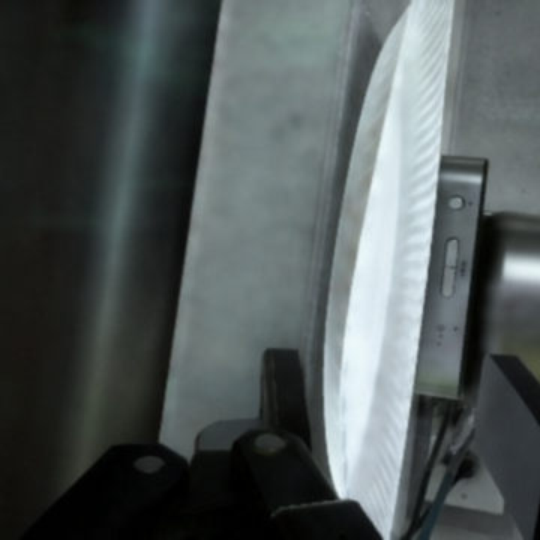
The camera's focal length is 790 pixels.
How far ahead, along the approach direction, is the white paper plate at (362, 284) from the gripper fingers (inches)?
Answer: 3.5 in from the fingertips.
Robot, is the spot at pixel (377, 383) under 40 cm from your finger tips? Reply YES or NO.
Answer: YES
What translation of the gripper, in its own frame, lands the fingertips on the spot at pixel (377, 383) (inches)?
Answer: The gripper should go 1.1 in to the right, 2.7 in down and 5.8 in forward.
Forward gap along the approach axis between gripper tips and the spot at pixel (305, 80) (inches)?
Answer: Roughly 2.0 in.
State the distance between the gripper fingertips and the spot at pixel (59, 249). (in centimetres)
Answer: My estimate: 11.2 cm.
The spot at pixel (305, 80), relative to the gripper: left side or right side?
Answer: For the spot at pixel (305, 80), it's left.
